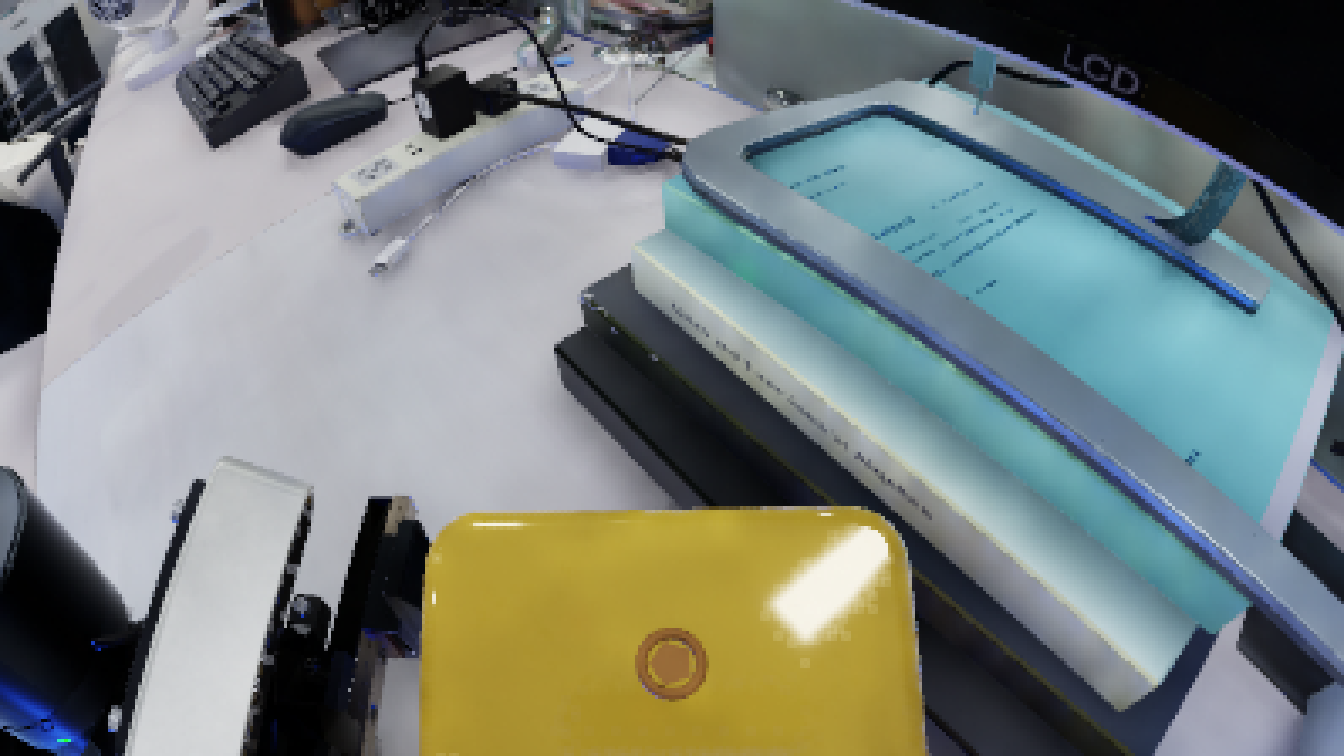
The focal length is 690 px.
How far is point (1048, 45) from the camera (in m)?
0.153
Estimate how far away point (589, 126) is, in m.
0.445
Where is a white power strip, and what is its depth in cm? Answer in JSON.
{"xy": [359, 190], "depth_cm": 37.3}
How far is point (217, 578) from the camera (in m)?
0.099
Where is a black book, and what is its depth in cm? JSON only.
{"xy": [700, 372], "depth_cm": 26.0}
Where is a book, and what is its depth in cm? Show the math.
Location: (771, 359)
Endpoints: (873, 492), (938, 416)
Size in the image = sqrt((938 - 873)^2 + (492 - 416)^2) = 100 px
Physical size ≈ 3.2 cm
Depth = focal length * physical size / size in the image = 690 * 3.2 / 100 = 22.1 cm
